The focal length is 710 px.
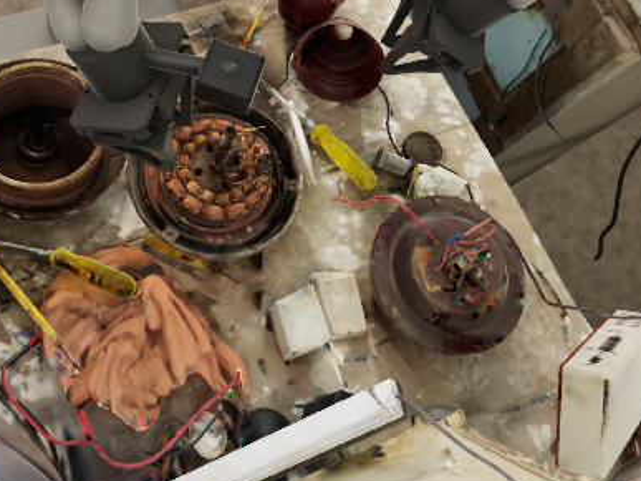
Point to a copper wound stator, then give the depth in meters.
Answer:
(217, 184), 0.772 meters

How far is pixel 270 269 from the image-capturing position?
2.698ft

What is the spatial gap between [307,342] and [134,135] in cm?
33.9

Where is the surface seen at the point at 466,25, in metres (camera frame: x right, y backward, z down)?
(0.128, -0.648, -0.190)

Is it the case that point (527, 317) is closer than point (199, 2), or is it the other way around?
point (527, 317)

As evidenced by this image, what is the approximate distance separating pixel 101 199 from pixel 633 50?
0.653 meters

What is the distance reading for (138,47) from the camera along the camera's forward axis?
49.2 cm

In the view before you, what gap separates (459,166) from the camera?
3.102 feet

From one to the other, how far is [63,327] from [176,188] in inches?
7.39

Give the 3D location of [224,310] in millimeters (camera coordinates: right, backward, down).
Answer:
(-109, -790, 79)

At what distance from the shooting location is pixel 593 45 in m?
0.920

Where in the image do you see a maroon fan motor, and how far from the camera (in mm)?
[413,269], 799 mm

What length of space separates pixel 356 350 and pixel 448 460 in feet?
0.606

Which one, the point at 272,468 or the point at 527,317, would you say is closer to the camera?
the point at 272,468

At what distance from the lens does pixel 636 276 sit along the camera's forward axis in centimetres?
193.9

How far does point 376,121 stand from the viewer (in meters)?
0.932

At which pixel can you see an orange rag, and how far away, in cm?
(115,342), 68.8 cm

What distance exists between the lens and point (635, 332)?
78.0cm

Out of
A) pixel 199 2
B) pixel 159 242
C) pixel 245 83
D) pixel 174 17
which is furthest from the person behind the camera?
pixel 199 2

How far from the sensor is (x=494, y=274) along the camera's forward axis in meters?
0.825
